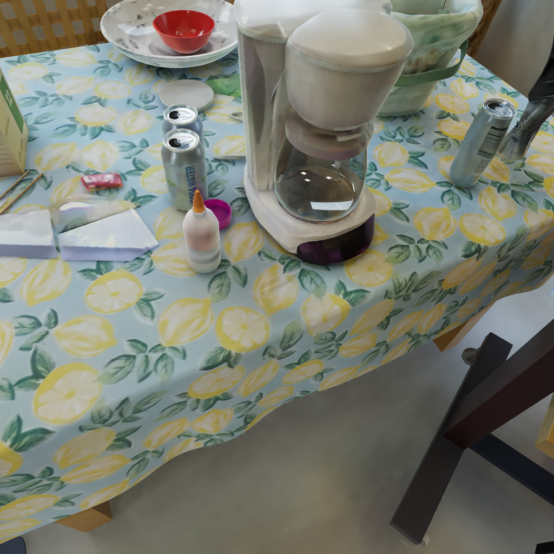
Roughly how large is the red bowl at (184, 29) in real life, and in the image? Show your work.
Real size ~ 12.3 cm
Opposite edges: (156, 31), (212, 31)
Size in pixels = 212 - 156 = 56 px
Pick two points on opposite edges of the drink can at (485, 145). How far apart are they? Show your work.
Real size ~ 6.1 cm
Opposite edges: (465, 134), (497, 151)
Size in pixels = sqrt((497 - 465)**2 + (151 - 134)**2) = 36 px
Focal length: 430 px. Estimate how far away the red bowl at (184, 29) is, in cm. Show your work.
Distance = focal length * real size / size in pixels = 430 * 12.3 / 56 = 94.4 cm
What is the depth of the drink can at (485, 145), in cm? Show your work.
Distance = focal length * real size / size in pixels = 430 * 6.1 / 36 = 72.9 cm
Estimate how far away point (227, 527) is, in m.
1.099
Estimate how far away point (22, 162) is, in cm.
74.7
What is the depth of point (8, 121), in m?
0.713
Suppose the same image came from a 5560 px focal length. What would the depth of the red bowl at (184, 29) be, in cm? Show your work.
Distance = focal length * real size / size in pixels = 5560 * 12.3 / 56 = 1221.2 cm
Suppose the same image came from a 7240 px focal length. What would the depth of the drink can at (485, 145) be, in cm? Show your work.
Distance = focal length * real size / size in pixels = 7240 * 6.1 / 36 = 1226.8 cm
